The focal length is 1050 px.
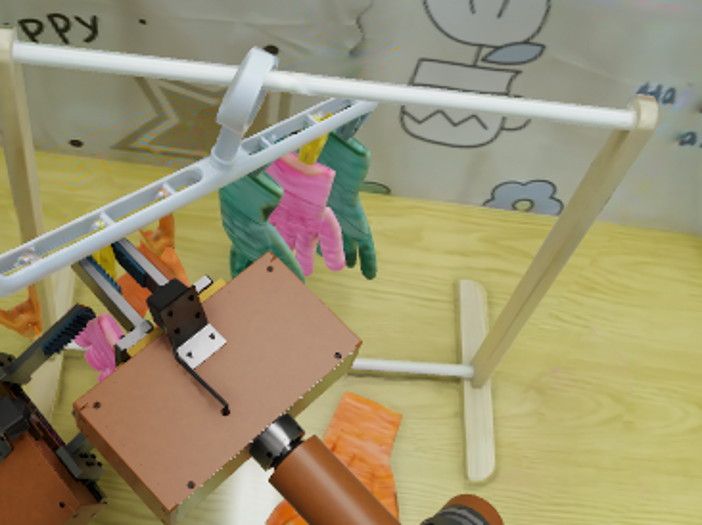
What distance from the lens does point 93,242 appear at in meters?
0.661

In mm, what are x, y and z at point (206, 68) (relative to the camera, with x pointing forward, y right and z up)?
(676, -93, 125)

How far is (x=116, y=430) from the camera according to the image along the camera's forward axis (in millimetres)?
623

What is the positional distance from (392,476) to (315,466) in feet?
1.353

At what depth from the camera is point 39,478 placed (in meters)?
0.762

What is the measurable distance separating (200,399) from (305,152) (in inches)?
11.22

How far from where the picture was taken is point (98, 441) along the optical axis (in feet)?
2.087

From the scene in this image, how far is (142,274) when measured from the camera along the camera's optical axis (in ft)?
2.240

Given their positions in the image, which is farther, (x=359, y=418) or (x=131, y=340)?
(x=359, y=418)

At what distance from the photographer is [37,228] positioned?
0.835 meters

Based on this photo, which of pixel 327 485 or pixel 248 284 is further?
pixel 248 284

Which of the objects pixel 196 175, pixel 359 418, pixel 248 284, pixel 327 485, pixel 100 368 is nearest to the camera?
pixel 327 485

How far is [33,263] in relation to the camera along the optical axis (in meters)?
0.639

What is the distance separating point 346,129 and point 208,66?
241 millimetres

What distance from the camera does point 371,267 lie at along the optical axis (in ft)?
3.319

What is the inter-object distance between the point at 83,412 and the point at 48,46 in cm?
23.0

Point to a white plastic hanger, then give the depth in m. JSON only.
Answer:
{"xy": [244, 112], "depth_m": 0.673}

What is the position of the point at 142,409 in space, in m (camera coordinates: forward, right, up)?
(0.631, -0.123, -0.086)

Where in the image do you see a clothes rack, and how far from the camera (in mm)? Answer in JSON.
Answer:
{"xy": [633, 131], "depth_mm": 713}
